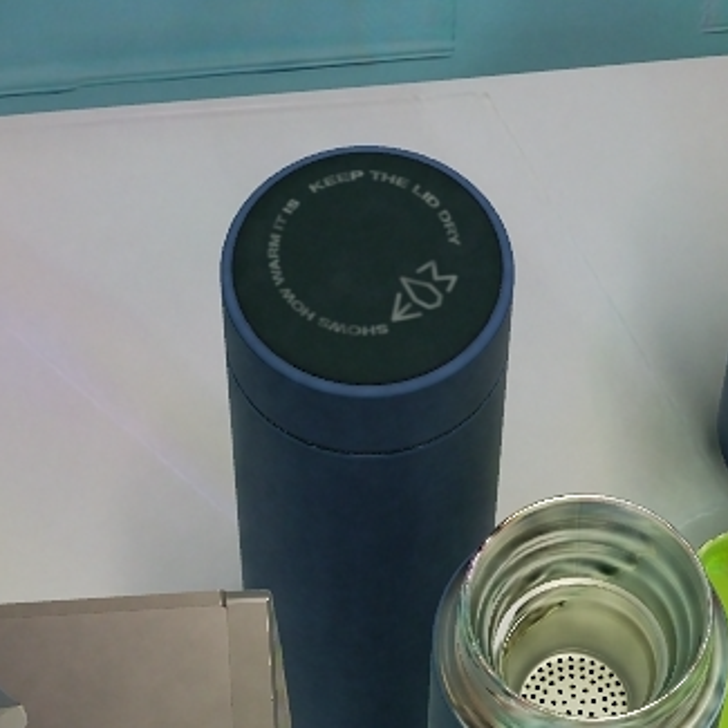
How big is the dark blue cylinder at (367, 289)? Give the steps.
True size ~ 6.8 cm
Opposite edges: (367, 145), (367, 454)
Size in pixels = 454 - 145 = 309 px
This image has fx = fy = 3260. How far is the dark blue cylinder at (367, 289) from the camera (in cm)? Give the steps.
Distance = focal length * true size / size in pixels = 3260 * 6.8 / 309 = 71.7 cm
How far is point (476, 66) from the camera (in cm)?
101.0
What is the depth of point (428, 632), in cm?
79.6
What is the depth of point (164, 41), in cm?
97.7
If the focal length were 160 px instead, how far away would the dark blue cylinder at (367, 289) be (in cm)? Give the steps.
Distance = focal length * true size / size in pixels = 160 * 6.8 / 309 = 3.5 cm
